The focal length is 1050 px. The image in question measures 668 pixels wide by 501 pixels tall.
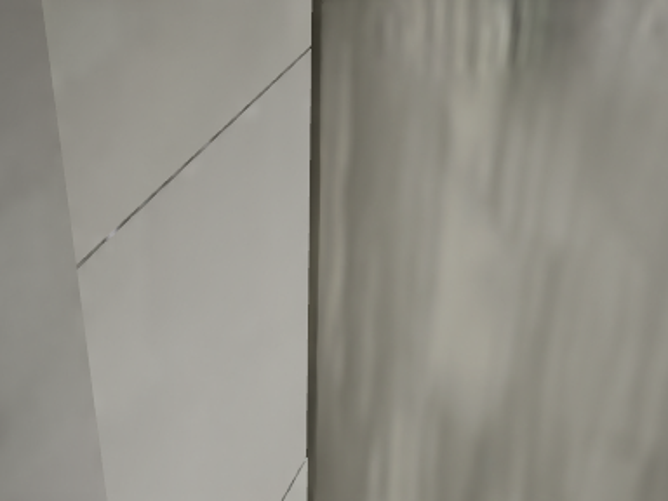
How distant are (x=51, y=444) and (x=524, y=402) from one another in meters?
0.861

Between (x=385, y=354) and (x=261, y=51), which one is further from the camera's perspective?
(x=385, y=354)

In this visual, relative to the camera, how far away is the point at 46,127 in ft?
0.537

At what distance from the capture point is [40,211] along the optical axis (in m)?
0.167

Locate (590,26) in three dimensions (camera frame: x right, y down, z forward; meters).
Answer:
(0.196, -0.171, 0.805)

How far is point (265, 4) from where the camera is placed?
0.673 metres

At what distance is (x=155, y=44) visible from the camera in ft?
1.790

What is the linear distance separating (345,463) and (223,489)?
36.3cm

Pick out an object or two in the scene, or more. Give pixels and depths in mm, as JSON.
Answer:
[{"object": "light gray panel", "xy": [300, 479], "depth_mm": 981}]

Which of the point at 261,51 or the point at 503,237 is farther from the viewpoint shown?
the point at 503,237

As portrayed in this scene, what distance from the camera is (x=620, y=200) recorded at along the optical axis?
868 millimetres

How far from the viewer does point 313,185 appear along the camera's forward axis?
0.967 metres

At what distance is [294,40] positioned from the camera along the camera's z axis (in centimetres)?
73.7

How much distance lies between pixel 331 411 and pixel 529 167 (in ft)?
1.199

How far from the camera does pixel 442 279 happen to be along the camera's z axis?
3.178 ft

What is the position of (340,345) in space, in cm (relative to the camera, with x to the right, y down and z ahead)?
(0.6, 9.5, 105.2)

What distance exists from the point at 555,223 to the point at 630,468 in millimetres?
269

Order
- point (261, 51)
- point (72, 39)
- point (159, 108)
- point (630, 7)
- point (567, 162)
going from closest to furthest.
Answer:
point (72, 39) → point (159, 108) → point (261, 51) → point (630, 7) → point (567, 162)
